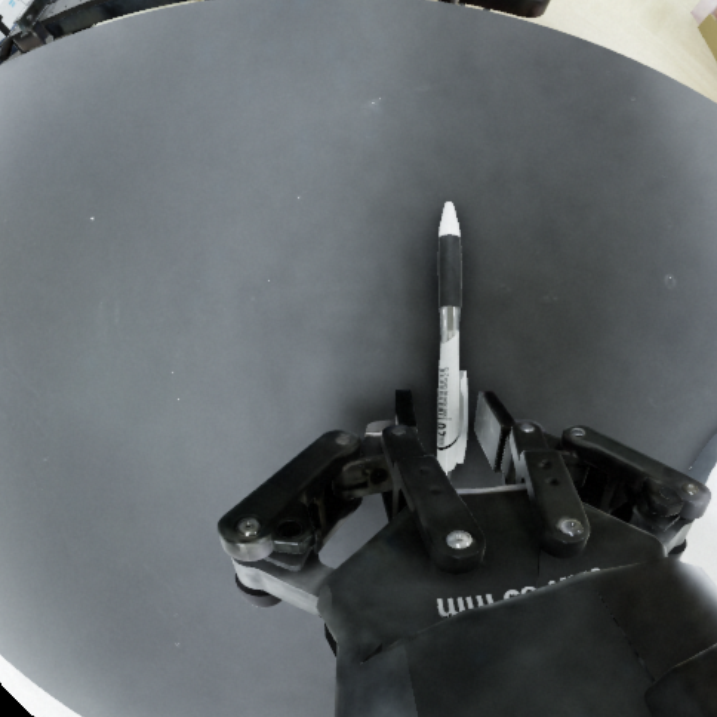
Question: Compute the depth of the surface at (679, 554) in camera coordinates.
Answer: Along the camera's viewing axis, the surface at (679, 554) is 2.9 in out.

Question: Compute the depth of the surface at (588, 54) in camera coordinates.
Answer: Along the camera's viewing axis, the surface at (588, 54) is 6.8 in out.

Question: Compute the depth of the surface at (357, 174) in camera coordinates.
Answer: Along the camera's viewing axis, the surface at (357, 174) is 7.1 in out.

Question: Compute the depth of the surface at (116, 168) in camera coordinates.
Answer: Along the camera's viewing axis, the surface at (116, 168) is 7.6 in out.

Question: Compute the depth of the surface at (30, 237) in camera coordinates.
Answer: Along the camera's viewing axis, the surface at (30, 237) is 7.7 in out.

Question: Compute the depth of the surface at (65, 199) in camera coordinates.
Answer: Along the camera's viewing axis, the surface at (65, 199) is 7.7 in out.

